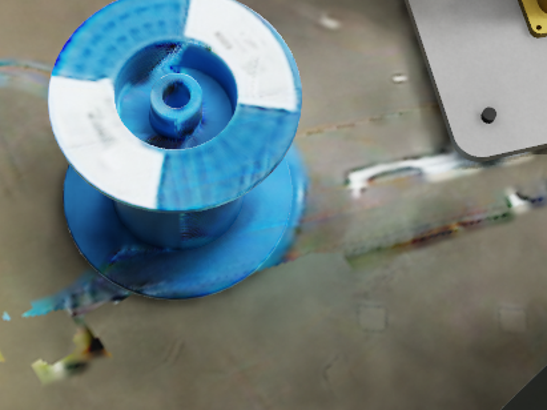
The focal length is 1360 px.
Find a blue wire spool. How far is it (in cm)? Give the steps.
Pixel: (222, 88)
Opposite edges: (57, 144), (291, 144)
Span in pixels = 291 - 57 = 234 px
True span ≈ 20.6 cm
Distance = focal length · true span / span in pixels = 1360 · 20.6 / 234 = 119.7 cm
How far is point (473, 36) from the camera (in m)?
1.548
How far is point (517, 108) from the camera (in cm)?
151.3
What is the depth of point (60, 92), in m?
1.218
